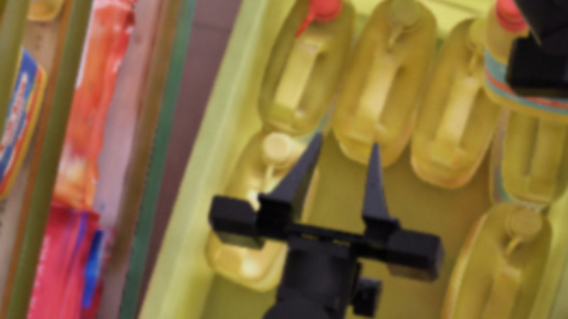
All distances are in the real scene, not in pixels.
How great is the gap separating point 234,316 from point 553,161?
0.41 m

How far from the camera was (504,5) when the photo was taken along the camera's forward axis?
1.51 meters

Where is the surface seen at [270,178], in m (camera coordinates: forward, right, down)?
(1.794, -0.013, 0.018)

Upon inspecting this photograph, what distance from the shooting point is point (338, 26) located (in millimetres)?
1840

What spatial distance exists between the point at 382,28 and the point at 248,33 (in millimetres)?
150

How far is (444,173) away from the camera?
183.0 centimetres

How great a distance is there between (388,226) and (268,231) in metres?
0.10

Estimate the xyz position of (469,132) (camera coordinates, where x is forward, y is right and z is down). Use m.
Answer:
(1.825, 0.179, -0.026)

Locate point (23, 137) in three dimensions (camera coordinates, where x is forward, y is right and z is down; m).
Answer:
(1.924, -0.265, -0.023)

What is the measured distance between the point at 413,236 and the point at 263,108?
39.1cm

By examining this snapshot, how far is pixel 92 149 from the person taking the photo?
227.2 centimetres

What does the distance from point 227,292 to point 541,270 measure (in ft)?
1.18

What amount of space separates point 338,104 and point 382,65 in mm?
74

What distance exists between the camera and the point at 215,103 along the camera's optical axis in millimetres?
1753

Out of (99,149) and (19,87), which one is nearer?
(19,87)

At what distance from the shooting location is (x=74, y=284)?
7.237 ft

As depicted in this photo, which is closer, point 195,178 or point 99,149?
point 195,178

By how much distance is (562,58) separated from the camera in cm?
141.2

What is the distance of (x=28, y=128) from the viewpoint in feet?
6.35

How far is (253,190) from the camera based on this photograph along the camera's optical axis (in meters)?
1.79
